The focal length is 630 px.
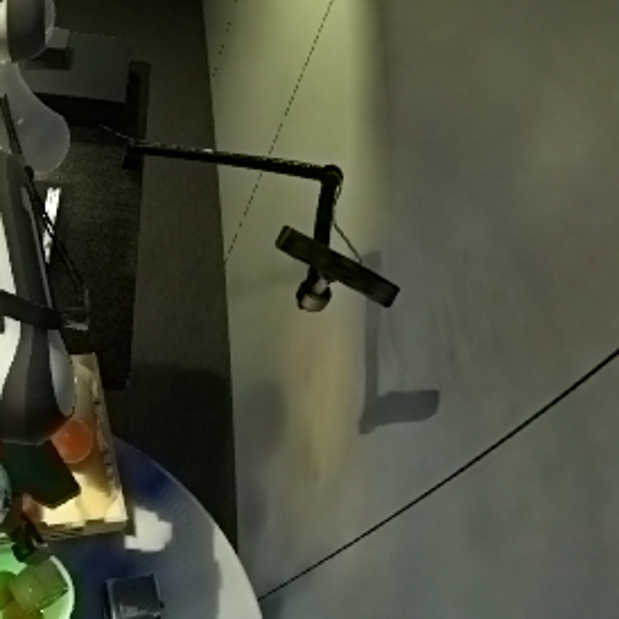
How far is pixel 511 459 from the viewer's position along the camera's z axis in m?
0.900

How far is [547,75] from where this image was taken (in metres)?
0.928

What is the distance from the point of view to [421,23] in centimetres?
132.8

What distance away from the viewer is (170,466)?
211.1 cm

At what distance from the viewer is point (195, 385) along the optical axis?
2.357m

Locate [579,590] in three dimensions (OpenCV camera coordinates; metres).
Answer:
(0.369, 0.336, 0.708)

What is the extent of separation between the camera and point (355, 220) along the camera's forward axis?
156.1cm

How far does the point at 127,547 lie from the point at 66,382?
49.6 cm

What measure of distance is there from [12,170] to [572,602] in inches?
31.76

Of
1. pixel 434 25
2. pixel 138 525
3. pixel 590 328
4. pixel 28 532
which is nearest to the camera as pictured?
pixel 28 532

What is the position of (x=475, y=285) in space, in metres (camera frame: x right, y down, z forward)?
(0.288, -0.047, 1.065)

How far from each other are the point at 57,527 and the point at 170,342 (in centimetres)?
165.0

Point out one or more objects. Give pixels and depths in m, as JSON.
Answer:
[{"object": "green bowl", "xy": [64, 604], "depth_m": 0.747}]

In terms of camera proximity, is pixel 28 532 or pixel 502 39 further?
pixel 502 39

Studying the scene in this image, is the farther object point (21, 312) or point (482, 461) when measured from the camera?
point (482, 461)

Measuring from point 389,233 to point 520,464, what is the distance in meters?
0.650

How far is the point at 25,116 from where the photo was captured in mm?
793

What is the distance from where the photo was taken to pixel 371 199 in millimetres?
1491
